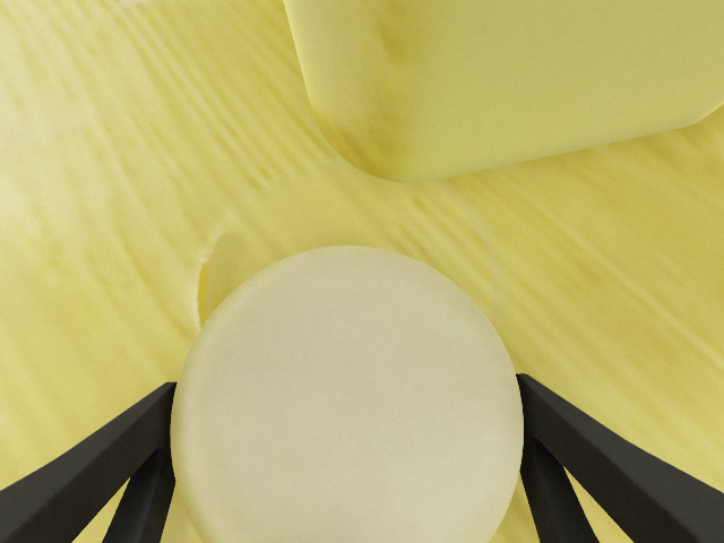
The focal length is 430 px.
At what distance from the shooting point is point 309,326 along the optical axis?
0.106 m

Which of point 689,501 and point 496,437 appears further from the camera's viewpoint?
point 496,437

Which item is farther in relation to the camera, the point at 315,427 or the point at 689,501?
the point at 315,427

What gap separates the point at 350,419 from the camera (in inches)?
3.91

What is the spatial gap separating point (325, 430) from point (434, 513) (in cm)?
2.9

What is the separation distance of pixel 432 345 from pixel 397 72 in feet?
0.210

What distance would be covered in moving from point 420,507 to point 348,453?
1.9cm

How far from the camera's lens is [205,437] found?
97mm

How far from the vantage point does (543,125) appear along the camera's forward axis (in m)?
0.131

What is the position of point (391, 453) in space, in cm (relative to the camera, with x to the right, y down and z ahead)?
(0.7, 4.1, 9.7)

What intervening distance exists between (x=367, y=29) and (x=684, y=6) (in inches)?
2.76

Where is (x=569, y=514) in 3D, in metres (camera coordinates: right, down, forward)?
(0.043, 0.051, 0.090)

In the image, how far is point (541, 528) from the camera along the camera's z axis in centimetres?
9.4

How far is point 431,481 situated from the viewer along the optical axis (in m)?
0.096

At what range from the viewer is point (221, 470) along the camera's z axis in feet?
0.312

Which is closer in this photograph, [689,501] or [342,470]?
[689,501]

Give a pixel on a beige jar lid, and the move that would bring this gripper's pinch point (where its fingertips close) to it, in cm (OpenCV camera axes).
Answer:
(330, 411), offset (-0.4, 0.1, -1.0)

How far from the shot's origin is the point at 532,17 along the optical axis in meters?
0.085
